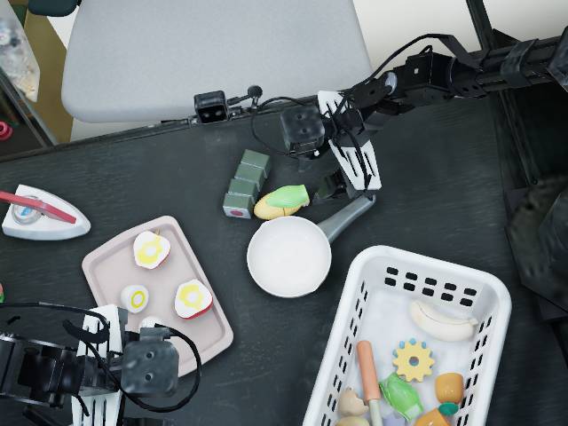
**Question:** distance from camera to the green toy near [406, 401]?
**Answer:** around 41.4 inches

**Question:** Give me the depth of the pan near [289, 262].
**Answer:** around 45.0 inches

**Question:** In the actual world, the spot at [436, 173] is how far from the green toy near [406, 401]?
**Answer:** around 13.0 inches

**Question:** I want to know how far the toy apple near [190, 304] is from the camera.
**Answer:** around 43.6 inches

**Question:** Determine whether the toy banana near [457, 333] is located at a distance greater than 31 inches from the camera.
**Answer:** yes

